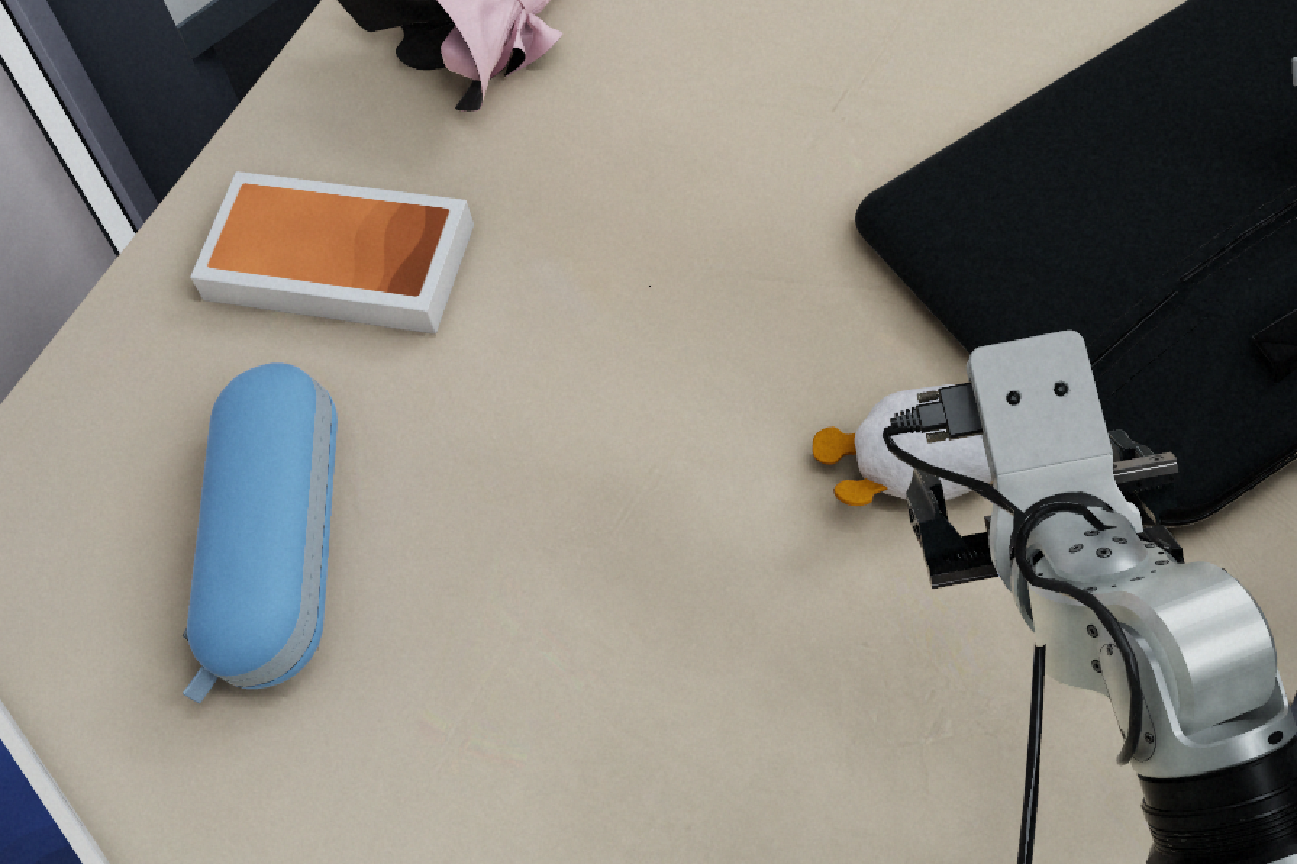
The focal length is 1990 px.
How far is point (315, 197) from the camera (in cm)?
132.7
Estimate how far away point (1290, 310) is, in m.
1.134
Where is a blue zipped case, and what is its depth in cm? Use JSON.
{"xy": [268, 437], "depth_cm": 117.8}
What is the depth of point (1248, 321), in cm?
113.2
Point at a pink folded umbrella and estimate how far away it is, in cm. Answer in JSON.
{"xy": [461, 12], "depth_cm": 133.1}
